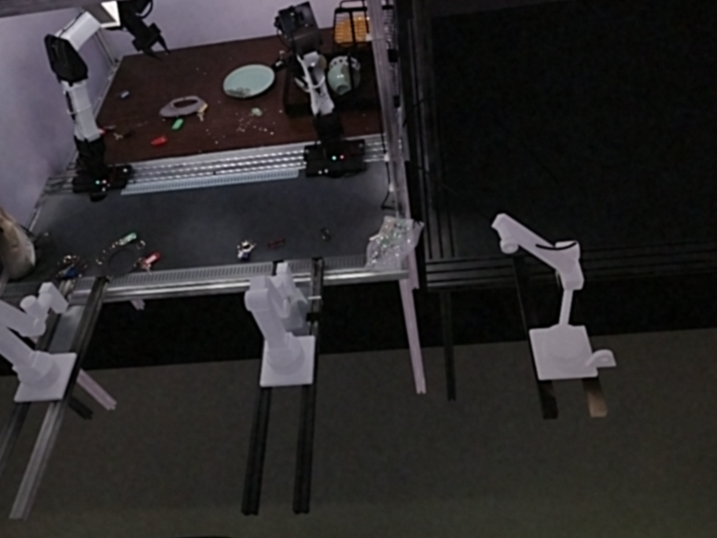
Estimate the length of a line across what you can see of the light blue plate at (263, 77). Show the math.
Real span: about 20.1 cm
Edge pixels: (223, 89), (274, 72)
Apparent span = sqrt((274 - 223)^2 + (89 - 72)^2) = 54 px
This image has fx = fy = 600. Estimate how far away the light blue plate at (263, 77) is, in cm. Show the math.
Depth = focal length * real span / apparent span = 600 * 20.1 / 54 = 223.3 cm
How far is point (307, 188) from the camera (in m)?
1.869
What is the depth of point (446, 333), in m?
1.817
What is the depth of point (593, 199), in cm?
166.9
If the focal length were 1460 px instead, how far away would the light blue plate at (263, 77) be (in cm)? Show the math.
Depth = focal length * real span / apparent span = 1460 * 20.1 / 54 = 543.4 cm
